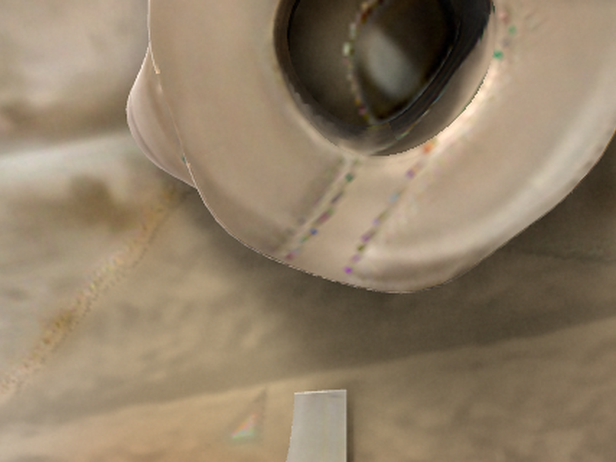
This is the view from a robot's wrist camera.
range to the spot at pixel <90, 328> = 10.9 cm
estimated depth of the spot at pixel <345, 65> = 9.1 cm
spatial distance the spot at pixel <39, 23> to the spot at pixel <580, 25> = 7.0 cm
